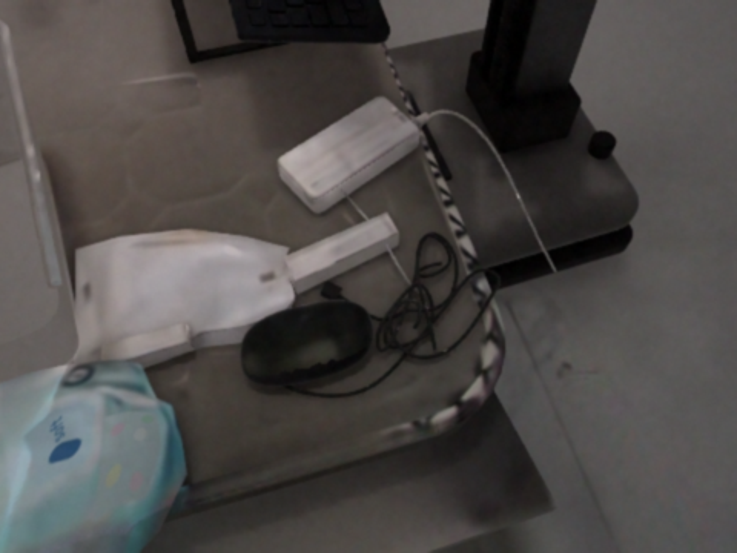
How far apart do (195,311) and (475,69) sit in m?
0.67

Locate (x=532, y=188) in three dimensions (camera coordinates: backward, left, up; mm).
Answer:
(-1025, -258, 139)

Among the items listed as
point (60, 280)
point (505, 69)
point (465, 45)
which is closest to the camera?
point (60, 280)

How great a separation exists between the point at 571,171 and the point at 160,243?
67.7cm

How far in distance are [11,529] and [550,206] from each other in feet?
2.64

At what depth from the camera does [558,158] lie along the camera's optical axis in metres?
1.05

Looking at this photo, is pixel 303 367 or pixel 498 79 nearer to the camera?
pixel 303 367

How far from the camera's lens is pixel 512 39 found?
2.973 feet

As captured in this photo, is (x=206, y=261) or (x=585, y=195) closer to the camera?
(x=206, y=261)

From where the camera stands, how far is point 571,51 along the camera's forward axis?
94.5 cm

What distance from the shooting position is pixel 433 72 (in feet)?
3.79

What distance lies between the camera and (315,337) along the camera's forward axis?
559 millimetres

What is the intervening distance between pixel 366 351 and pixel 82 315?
262 millimetres

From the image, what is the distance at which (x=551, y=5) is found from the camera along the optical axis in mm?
858

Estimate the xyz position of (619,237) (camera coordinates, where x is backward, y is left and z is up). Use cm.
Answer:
(-108.8, -42.2, 6.6)

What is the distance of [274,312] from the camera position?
0.60 metres

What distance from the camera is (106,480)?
50.0 cm
